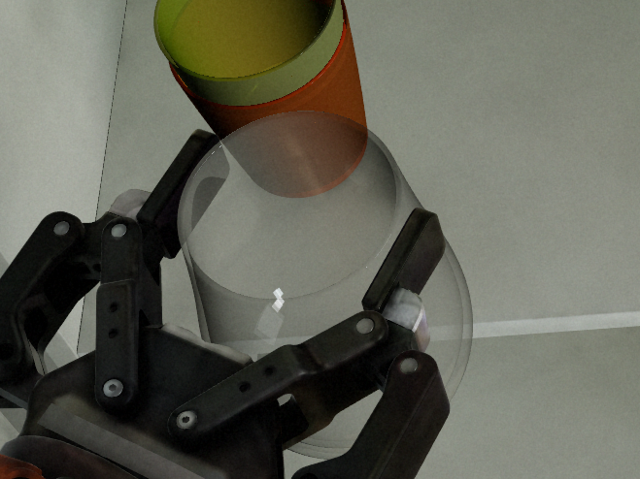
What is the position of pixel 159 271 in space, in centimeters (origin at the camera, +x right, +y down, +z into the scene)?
(-5.0, 1.0, 61.2)

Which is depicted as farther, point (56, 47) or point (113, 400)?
point (56, 47)

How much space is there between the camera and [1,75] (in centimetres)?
78.3

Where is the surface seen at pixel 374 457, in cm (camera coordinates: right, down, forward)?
(1.5, 6.0, 53.4)

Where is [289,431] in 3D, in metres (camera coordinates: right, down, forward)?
(-0.009, 0.057, 0.574)

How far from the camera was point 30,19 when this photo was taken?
818mm

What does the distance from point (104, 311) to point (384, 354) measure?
84 mm

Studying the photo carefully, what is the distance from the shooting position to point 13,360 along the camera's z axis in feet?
1.90

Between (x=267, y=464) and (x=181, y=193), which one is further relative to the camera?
(x=181, y=193)

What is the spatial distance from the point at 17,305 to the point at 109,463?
0.08 meters

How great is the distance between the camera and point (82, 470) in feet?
1.72

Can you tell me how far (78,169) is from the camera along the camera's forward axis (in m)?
0.86

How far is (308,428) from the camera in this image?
0.57 m

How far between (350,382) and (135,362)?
0.06 m

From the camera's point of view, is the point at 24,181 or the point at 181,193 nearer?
the point at 181,193

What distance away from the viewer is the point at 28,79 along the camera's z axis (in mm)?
811

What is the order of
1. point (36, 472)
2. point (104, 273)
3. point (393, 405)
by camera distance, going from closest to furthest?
point (36, 472), point (393, 405), point (104, 273)

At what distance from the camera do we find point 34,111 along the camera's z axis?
32.04 inches

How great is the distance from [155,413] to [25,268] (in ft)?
0.23

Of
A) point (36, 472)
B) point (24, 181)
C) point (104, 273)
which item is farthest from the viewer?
point (24, 181)

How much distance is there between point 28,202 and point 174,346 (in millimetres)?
246

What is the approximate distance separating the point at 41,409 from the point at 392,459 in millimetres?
107

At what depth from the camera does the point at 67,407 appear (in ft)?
1.86
